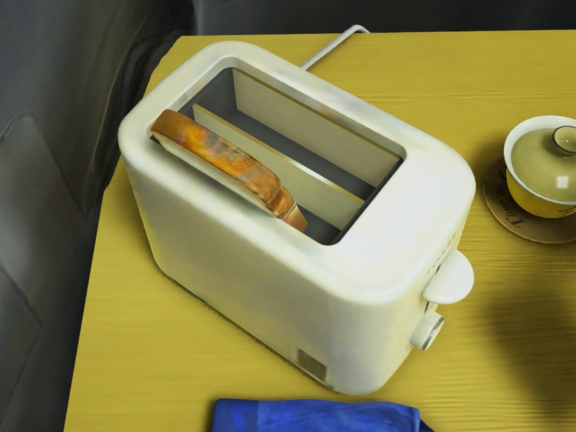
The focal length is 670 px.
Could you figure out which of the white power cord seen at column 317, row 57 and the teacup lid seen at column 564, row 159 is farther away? My answer is the white power cord.
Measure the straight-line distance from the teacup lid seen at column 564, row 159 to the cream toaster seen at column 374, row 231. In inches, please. About 8.8 in.
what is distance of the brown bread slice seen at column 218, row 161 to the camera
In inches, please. Estimated at 13.8 in.
